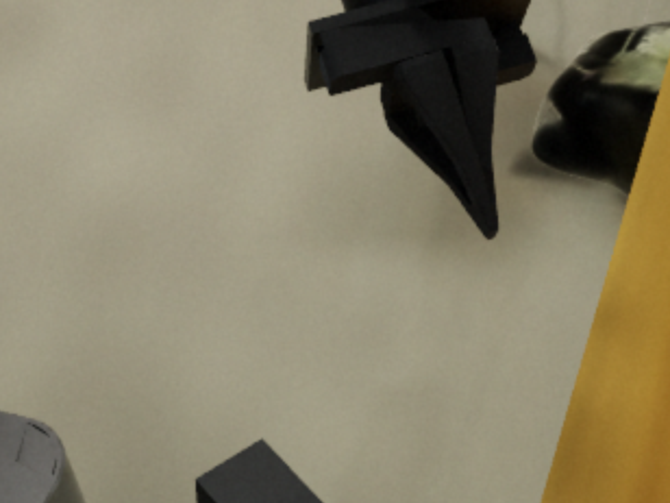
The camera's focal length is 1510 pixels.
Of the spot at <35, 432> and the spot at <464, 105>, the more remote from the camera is the spot at <35, 432>.
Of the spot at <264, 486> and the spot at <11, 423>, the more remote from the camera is the spot at <11, 423>.
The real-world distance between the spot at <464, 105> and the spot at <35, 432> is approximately 30.0 inches.
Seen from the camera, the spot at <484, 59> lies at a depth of 24.5 inches.
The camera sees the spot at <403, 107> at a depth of 26.0 inches.
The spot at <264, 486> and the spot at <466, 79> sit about 10.2 inches from each other.
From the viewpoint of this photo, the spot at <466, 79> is 24.5 inches away.
